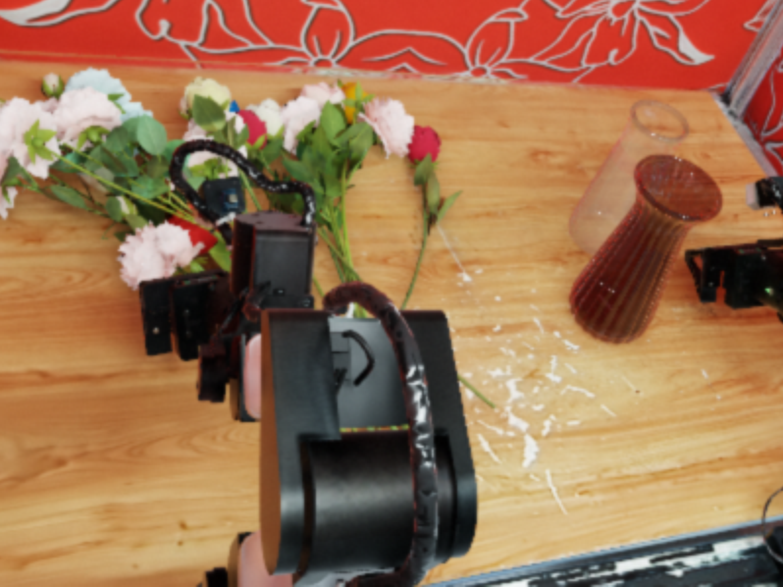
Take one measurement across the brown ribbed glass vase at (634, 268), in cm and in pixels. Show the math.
Actual size ≈ 22.3 cm
Edges: (597, 339), (691, 163)
Size in the image = sqrt((691 - 597)^2 + (339 - 163)^2) = 200 px
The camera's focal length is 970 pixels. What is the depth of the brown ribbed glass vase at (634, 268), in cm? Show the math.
Distance = focal length * actual size / size in the image = 970 * 22.3 / 200 = 108.2 cm
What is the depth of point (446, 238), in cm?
114.9
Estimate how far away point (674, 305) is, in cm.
118.3
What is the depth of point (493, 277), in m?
1.126
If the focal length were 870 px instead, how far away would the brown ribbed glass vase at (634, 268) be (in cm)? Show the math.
Distance = focal length * actual size / size in the image = 870 * 22.3 / 200 = 97.0 cm
